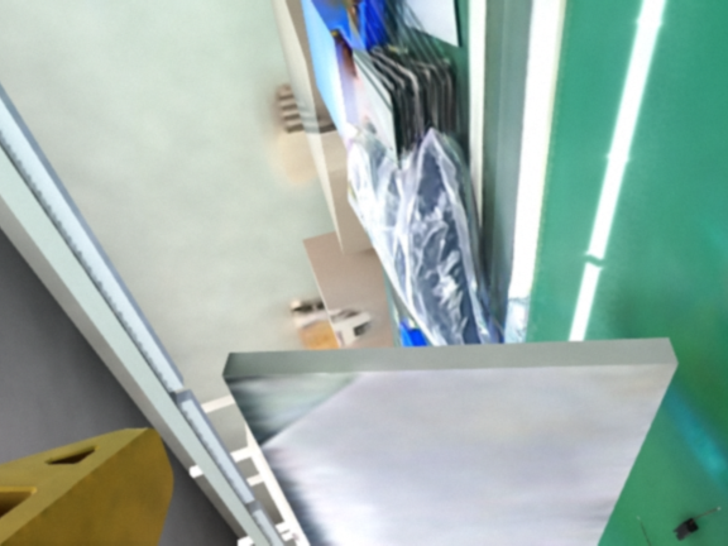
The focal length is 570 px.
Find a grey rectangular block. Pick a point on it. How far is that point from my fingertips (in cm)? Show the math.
Where the fingertips would meet: pixel (450, 442), depth ≈ 9.6 cm
Grey rectangular block: pixel (522, 473), depth ≈ 12.5 cm
Forward = object depth - fingertip depth = 12.5 - 9.6 = 2.9 cm
Right of the fingertips ≈ 1.6 cm
Down from the fingertips ≈ 1.5 cm
Total distance = √(forward² + right² + down²) = √(2.9² + 1.6² + 1.5²) = 3.6 cm
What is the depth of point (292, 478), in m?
0.126
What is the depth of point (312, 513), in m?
0.140
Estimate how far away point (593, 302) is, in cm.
52.6
